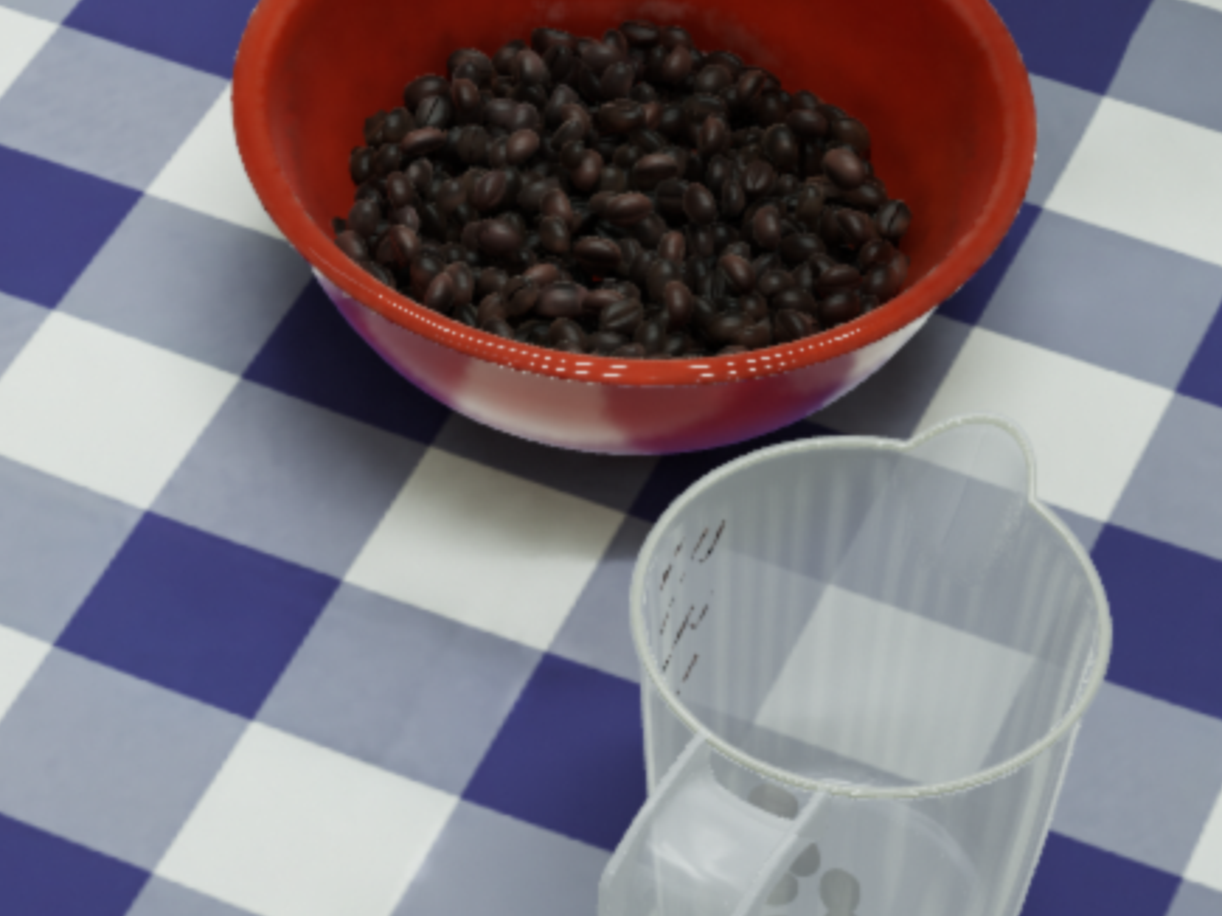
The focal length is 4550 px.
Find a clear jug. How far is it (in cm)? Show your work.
Pixel: (920, 757)
Edge pixels: (641, 671), (1106, 671)
Size in the image = 1106 - 641 = 465 px
Physical size: about 8.0 cm
Depth = focal length * physical size / size in the image = 4550 * 8.0 / 465 = 78.3 cm
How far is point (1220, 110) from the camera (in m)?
1.02
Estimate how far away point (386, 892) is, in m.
0.84
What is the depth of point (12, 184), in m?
0.98
